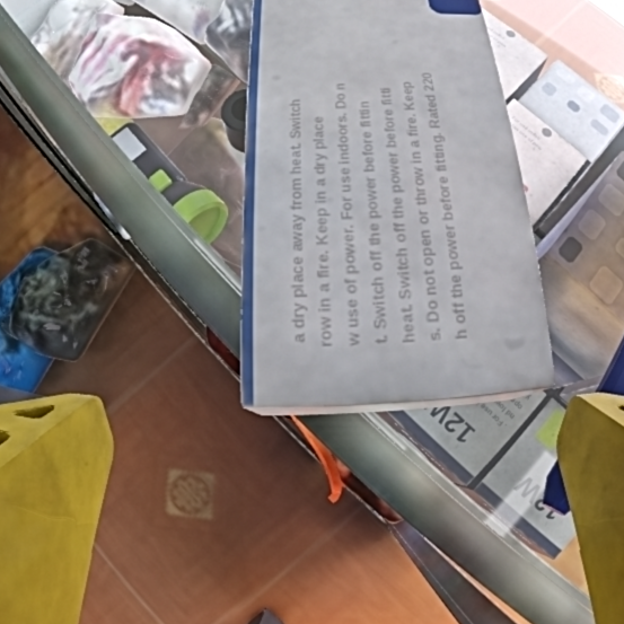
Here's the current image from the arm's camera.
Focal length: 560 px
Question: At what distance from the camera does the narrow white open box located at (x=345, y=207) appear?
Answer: 108 mm

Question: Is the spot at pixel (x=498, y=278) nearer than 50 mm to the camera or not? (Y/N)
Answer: N

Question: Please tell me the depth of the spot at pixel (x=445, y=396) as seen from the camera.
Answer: 99 mm

